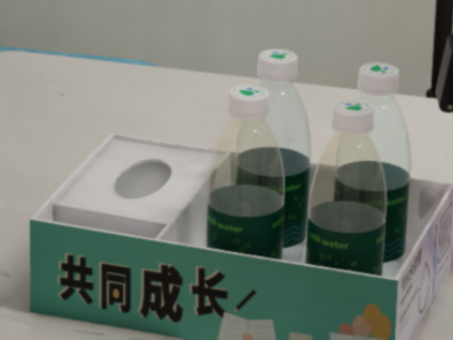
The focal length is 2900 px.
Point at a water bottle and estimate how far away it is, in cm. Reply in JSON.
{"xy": [254, 151], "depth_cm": 224.3}
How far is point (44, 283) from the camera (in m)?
2.286
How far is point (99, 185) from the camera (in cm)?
235.0
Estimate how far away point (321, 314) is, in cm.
223.7
